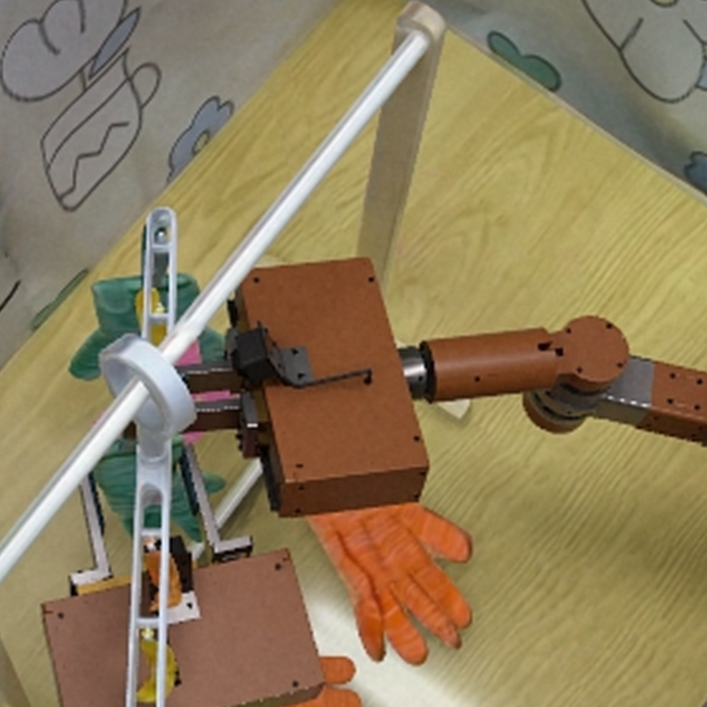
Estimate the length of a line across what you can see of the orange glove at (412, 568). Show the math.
Real size ≈ 10.8 cm
Opposite edges: (348, 597), (471, 542)
Apparent size = √((471 − 348)² + (597 − 542)²) = 135 px
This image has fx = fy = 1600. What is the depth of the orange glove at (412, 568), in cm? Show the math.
Distance = focal length × real size / apparent size = 1600 × 10.8 / 135 = 128.0 cm
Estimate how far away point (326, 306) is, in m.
1.001
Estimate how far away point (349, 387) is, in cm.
96.5
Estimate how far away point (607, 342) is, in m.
1.013
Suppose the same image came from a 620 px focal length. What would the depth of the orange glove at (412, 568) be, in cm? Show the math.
Distance = focal length × real size / apparent size = 620 × 10.8 / 135 = 49.6 cm
